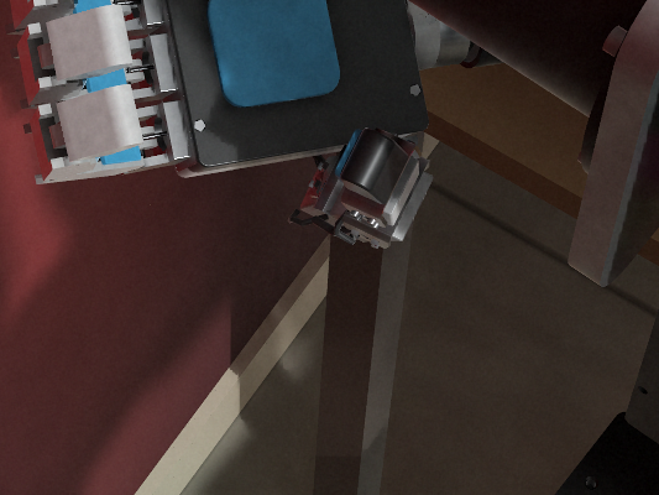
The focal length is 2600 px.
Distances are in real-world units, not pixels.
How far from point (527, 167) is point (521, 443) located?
2.529 ft

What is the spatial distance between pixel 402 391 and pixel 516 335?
0.368 feet

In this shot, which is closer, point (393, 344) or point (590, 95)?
point (590, 95)

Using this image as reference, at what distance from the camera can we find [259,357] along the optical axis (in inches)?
84.25

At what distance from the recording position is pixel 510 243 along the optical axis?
7.430 ft

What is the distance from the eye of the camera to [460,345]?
2216mm

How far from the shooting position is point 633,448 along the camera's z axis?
1770 millimetres

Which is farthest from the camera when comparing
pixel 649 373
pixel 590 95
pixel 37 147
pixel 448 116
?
pixel 448 116

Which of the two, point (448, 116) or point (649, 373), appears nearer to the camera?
point (649, 373)

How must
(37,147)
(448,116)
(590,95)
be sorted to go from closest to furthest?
(590,95), (37,147), (448,116)

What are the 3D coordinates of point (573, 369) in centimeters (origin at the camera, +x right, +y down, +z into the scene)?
(20.7, 10.4, 220.9)

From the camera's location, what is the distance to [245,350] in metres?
2.129

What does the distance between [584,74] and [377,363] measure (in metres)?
0.940

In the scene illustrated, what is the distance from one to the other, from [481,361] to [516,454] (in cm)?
9.0

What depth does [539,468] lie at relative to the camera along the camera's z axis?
7.100 feet

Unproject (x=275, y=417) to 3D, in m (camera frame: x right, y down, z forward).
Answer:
(-0.046, 0.143, 2.178)

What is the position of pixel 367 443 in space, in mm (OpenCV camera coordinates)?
(29, 150, 1990)

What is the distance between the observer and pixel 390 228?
1.126 metres

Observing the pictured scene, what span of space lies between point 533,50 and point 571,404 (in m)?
1.265

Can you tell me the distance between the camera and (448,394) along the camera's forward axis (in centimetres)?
219.4

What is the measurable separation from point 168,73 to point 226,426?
3.381 ft

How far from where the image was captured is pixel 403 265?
177.7cm

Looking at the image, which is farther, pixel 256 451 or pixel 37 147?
pixel 256 451
